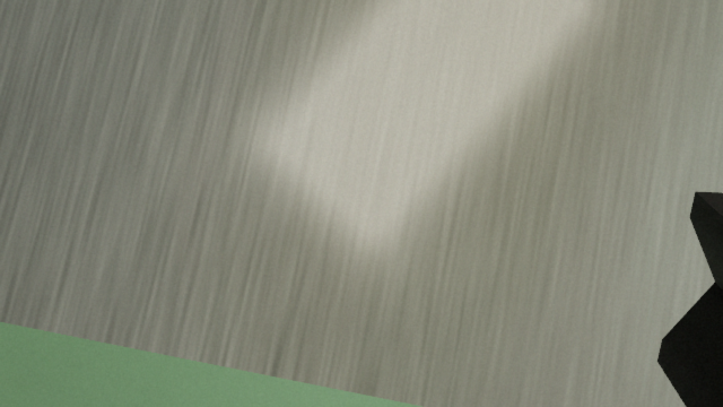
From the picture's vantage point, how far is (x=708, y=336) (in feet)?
0.282

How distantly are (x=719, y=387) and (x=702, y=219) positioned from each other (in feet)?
0.056

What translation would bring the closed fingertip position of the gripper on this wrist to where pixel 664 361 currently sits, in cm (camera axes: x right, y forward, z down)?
(3.8, -1.0, 1.7)

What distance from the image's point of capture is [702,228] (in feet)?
0.274

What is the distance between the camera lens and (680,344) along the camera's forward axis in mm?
89

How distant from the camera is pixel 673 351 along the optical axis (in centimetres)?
9.0

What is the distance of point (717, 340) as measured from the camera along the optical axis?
0.277 feet

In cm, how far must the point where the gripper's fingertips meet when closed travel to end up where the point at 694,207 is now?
4.2

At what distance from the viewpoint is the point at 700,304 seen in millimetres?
90

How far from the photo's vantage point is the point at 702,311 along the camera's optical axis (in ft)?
0.292

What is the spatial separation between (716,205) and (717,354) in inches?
0.61

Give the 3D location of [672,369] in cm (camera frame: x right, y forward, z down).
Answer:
(3.5, 8.9, 1.8)

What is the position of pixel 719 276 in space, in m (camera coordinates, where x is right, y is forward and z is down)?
(0.038, 0.086, 0.008)

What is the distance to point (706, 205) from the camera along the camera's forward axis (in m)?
0.083

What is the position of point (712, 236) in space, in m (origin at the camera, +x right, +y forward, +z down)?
(0.036, 0.081, 0.003)

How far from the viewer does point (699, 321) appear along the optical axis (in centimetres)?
8.8
